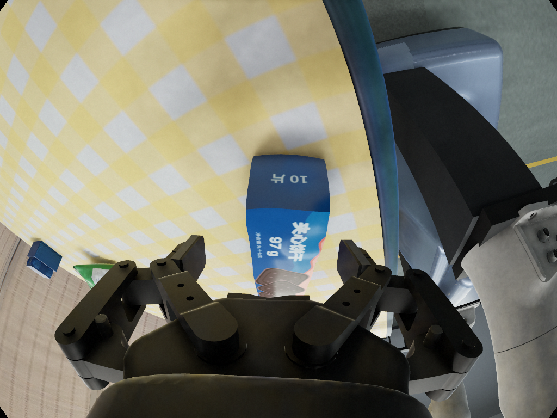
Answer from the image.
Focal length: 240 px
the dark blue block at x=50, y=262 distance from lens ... 31.4 centimetres
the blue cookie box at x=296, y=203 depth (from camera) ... 13.0 centimetres
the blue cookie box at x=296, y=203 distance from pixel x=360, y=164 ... 6.5 centimetres
